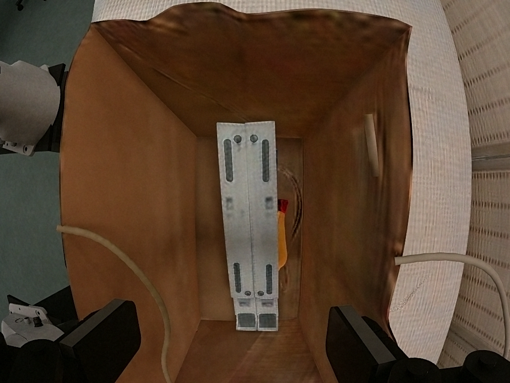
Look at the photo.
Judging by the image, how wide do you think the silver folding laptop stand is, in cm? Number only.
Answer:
6
